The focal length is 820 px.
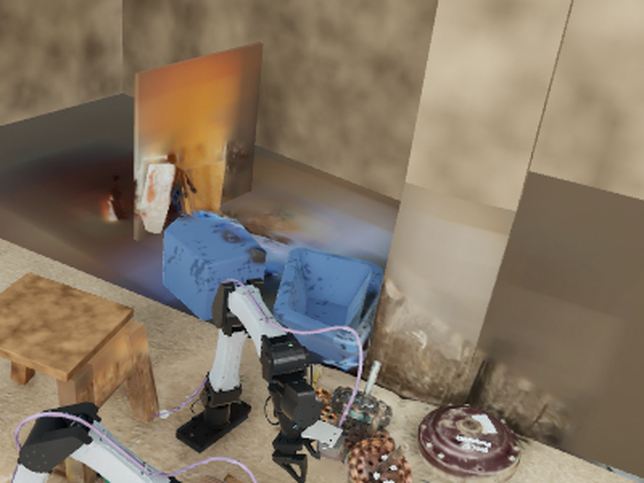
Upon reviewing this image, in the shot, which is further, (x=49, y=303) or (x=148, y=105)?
(x=148, y=105)

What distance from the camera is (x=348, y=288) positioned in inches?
102.48

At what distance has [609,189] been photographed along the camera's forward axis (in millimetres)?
1887

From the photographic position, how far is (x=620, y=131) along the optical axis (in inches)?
71.97

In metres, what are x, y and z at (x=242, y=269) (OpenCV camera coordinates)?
(-0.241, 0.085, 2.438)

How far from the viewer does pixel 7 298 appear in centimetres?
184.1

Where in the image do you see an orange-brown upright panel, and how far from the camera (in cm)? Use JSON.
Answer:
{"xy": [173, 168], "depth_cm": 253.1}

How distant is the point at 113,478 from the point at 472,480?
3.030 ft

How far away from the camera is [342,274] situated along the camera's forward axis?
2.602m

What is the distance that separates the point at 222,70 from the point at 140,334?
4.181 feet

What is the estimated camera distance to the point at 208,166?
8.481 feet

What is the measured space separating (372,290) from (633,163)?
86.3 cm

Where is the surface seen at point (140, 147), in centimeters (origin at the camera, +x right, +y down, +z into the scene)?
(-60.1, -31.1, 267.0)

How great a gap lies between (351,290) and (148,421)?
2.762 ft

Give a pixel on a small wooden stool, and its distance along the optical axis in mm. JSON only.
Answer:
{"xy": [78, 355], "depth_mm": 1711}

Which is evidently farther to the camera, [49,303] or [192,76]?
[192,76]

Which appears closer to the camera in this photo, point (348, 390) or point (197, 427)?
point (197, 427)

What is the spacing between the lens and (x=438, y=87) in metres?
1.926

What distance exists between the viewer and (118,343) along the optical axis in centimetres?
182.3
